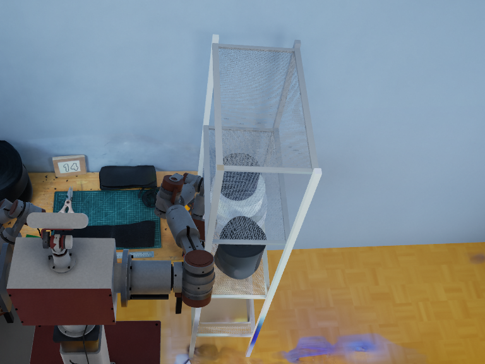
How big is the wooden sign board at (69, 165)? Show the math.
True size ≈ 13.6 cm
Edges: (53, 167), (85, 164)
Size in pixels = √((85 - 53)² + (167 - 164)²) = 32 px
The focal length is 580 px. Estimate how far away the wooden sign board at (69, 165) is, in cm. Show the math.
Distance from the camera = focal length · true size / size in pixels = 580 · 13.6 / 32 = 246.5 cm
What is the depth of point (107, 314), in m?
1.785
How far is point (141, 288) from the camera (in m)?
1.744
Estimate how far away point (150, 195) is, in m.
2.599
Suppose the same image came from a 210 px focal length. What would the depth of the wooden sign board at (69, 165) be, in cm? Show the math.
Distance from the camera = focal length · true size / size in pixels = 210 · 13.6 / 32 = 89.2 cm
